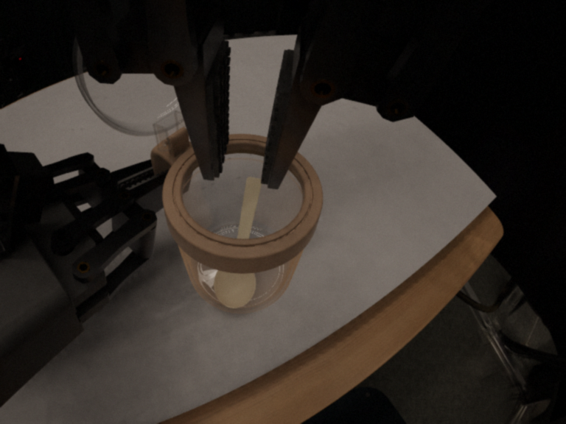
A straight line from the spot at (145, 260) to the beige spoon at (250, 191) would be 80 mm long.
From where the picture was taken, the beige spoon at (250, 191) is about 181 mm away.
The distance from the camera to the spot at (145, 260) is 143 mm.
